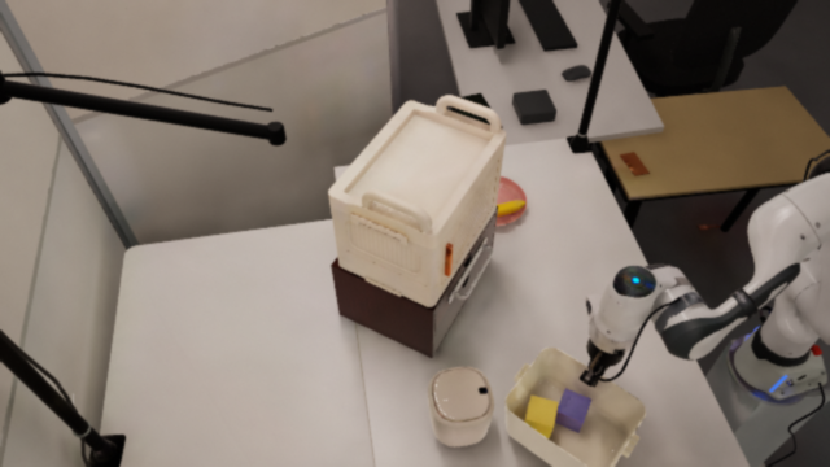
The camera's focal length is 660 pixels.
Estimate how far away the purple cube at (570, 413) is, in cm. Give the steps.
Real size: about 8.2 cm
Opposite edges: (565, 428), (578, 394)
Size in pixels = sqrt((578 - 565)^2 + (428 - 394)^2) = 36 px
Distance from the camera = focal length * real size / size in pixels = 660 * 8.2 / 36 = 150.3 cm
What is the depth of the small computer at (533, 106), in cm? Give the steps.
Real size: about 12.8 cm
Opposite edges: (515, 109), (553, 104)
Size in pixels = sqrt((553 - 515)^2 + (109 - 104)^2) = 38 px
Distance from the camera = focal length * real size / size in pixels = 660 * 12.8 / 38 = 222.3 cm
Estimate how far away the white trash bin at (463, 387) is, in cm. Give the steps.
Real size: about 17.0 cm
Opposite edges: (461, 367), (461, 445)
Size in pixels = 445 - 367 = 78 px
Distance from the camera = focal length * real size / size in pixels = 660 * 17.0 / 78 = 143.8 cm
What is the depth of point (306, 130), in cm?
217.7
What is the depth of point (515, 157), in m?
2.039
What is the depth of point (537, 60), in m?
2.422
